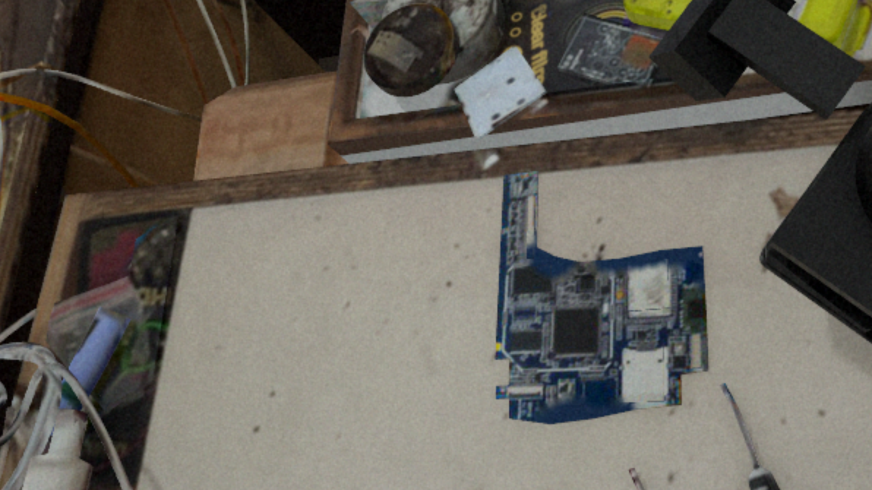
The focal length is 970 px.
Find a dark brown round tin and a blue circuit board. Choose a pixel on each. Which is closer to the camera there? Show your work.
Dark brown round tin: pixel (392, 56), depth ≈ 51.2 cm
Blue circuit board: pixel (648, 304), depth ≈ 44.2 cm
Comparison: 44.2 < 51.2
Closer to the camera: blue circuit board
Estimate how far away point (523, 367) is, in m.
0.452
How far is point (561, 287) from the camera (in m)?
0.461
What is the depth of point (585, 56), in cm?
50.4
